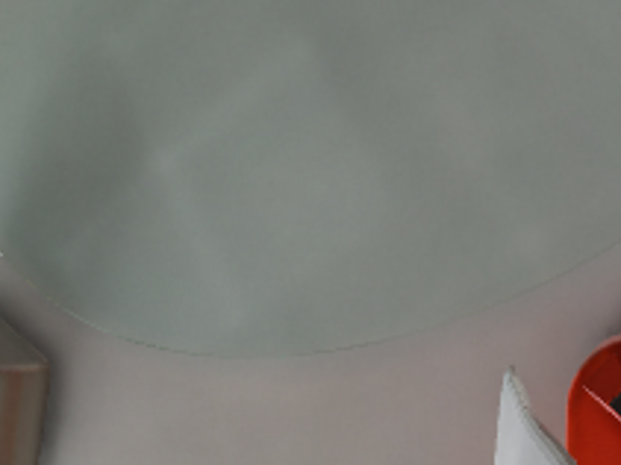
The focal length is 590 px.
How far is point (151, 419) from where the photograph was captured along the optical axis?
42.6 centimetres

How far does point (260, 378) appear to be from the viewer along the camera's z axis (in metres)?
0.384

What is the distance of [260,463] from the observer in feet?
1.247

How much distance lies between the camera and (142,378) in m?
0.432

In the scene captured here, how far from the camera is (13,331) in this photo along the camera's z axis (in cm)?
50.2

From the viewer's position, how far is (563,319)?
29.9 cm

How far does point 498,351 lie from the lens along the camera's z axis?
12.37 inches

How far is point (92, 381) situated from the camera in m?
0.458

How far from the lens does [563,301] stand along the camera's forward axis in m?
0.300
